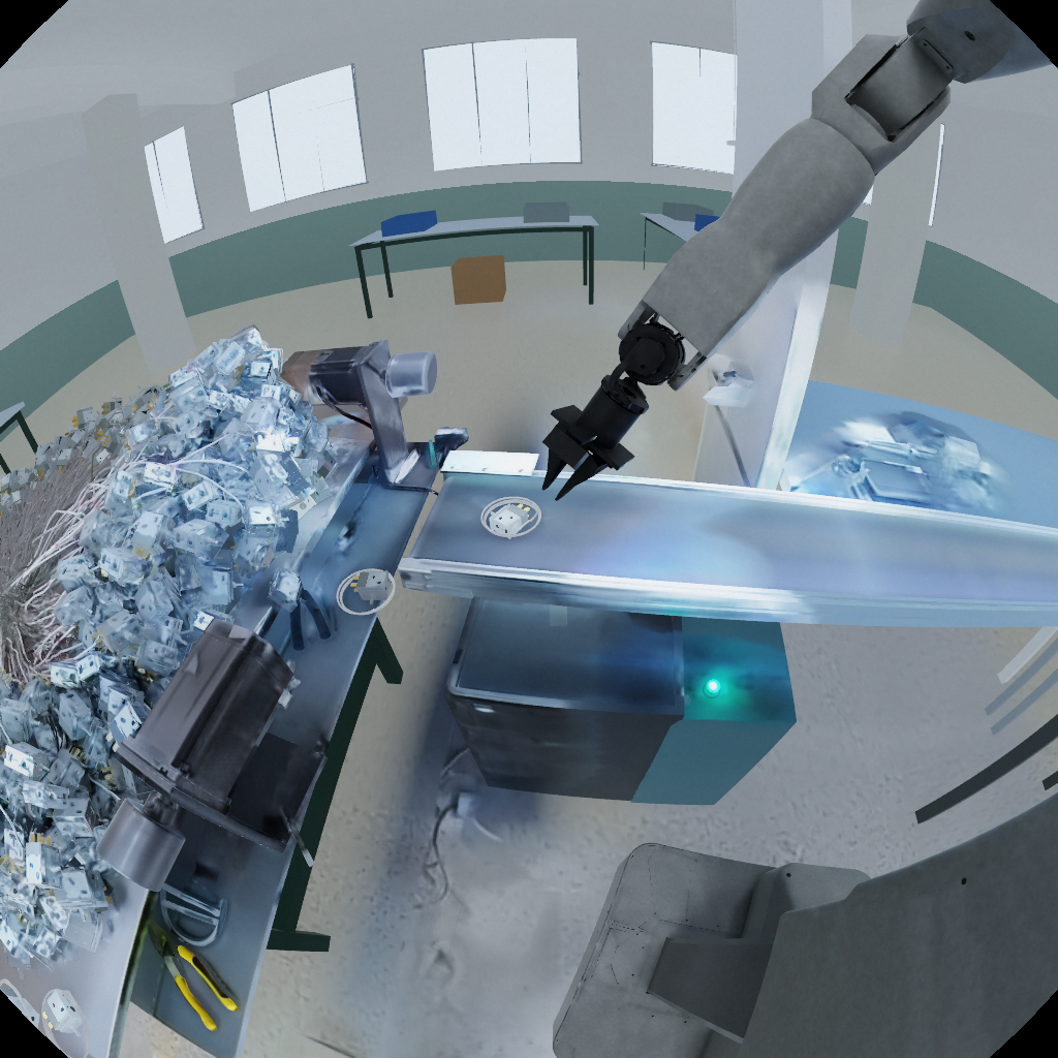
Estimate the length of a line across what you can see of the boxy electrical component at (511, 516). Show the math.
Real size ≈ 8.5 cm
Edge pixels: (483, 525), (539, 508)
Size in pixels = √((539 − 483)² + (525 − 508)²) = 59 px
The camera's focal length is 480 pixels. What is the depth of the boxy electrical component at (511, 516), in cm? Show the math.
Distance = focal length × real size / size in pixels = 480 × 8.5 / 59 = 69.2 cm
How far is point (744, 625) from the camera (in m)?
0.849
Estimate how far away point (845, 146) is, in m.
0.272
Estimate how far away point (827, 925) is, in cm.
21.5
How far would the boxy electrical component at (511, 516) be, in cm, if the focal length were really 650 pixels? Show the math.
Distance = focal length × real size / size in pixels = 650 × 8.5 / 59 = 93.6 cm
